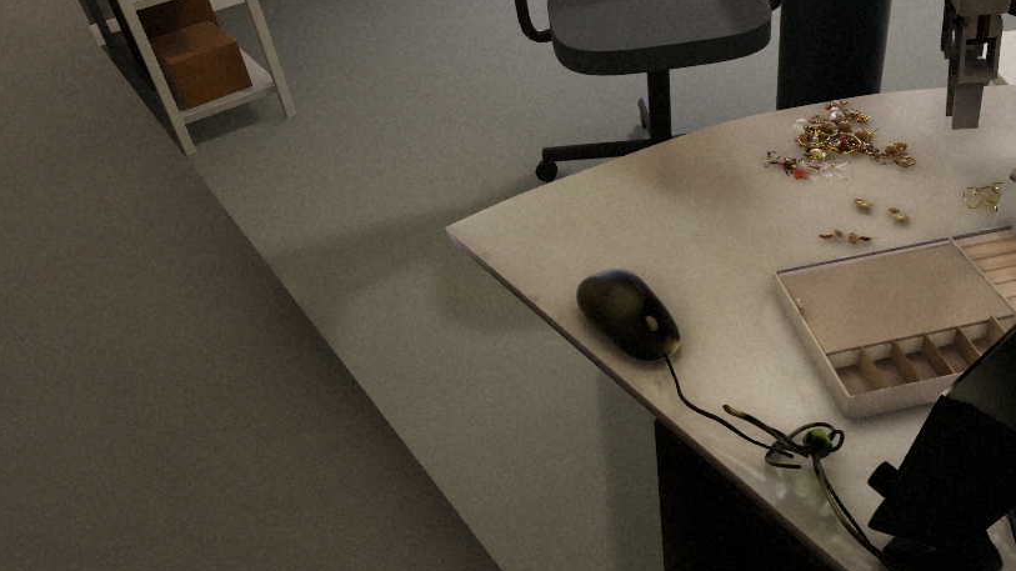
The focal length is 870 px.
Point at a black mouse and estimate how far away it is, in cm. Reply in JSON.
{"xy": [610, 290], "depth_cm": 70.3}
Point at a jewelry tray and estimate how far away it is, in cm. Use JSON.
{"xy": [915, 380], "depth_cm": 63.0}
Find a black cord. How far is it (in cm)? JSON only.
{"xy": [812, 446], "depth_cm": 58.0}
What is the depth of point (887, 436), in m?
0.615
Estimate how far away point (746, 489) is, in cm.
60.1
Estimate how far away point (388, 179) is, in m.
2.394
